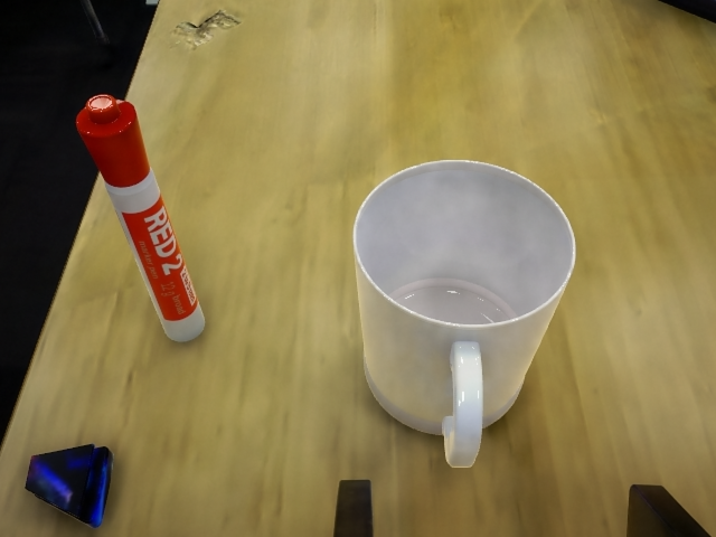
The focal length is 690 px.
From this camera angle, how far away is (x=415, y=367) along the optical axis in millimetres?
229

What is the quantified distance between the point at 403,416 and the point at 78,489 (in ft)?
0.394

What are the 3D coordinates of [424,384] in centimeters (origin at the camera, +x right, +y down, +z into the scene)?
(2.3, 4.0, 23.5)

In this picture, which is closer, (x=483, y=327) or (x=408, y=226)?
(x=483, y=327)

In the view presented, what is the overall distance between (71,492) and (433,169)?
0.173 metres

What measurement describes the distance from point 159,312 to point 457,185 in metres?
0.131

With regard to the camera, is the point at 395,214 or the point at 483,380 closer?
the point at 483,380

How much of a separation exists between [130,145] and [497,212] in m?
0.132

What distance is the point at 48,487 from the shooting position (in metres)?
0.248

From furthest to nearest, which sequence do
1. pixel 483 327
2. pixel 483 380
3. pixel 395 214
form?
pixel 395 214 → pixel 483 380 → pixel 483 327

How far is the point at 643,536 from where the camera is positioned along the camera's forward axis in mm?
144

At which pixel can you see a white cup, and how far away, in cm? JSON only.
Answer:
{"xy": [487, 276], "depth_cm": 28.6}

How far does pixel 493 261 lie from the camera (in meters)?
0.277

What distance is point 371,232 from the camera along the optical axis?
9.89 inches

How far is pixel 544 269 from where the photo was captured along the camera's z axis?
0.825 feet

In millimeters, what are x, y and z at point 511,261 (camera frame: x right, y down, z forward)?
(61, -3, 270)

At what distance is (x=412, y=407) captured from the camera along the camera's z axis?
255 mm

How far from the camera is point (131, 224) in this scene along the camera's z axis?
240 mm

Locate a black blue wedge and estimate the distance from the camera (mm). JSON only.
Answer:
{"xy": [91, 470], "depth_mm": 256}
